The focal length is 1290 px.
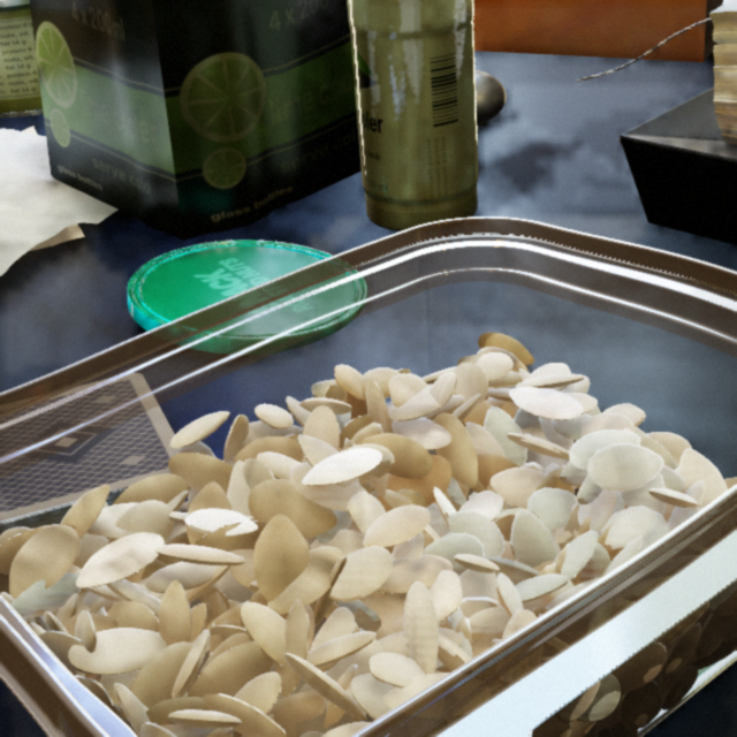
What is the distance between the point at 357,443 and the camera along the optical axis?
30.4 centimetres

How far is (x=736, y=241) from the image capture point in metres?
0.479

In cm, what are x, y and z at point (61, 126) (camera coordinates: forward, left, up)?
(57.7, 13.8, 10.9)

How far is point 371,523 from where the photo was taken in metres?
0.272

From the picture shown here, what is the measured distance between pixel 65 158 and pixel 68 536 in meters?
0.358

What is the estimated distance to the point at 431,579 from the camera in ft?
0.840

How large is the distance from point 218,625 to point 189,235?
291 mm

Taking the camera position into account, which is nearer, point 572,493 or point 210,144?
point 572,493

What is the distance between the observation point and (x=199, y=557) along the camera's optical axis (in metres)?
0.251

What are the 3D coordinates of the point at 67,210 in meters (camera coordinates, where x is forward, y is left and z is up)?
(0.565, 0.132, 0.069)

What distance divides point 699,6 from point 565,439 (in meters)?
0.433

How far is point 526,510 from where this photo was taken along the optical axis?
0.287 meters

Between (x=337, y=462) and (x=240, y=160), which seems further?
(x=240, y=160)

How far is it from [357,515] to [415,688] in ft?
0.159

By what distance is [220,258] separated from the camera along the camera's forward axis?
19.28 inches

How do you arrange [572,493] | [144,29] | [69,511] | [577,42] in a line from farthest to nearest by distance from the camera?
[577,42], [144,29], [572,493], [69,511]

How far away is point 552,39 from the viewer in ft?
2.359

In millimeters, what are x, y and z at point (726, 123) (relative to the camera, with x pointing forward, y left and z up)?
(482, -134, 92)

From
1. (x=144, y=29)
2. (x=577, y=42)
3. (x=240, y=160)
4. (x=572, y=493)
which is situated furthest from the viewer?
(x=577, y=42)

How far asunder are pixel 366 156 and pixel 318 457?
0.825 feet

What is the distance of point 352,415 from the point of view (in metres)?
0.316

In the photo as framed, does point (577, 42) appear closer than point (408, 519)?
No

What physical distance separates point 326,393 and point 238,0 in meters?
0.243
